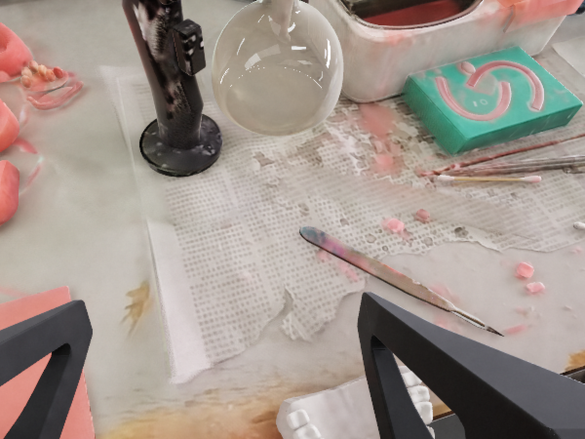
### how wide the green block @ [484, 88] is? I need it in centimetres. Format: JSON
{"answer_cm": 10.9}

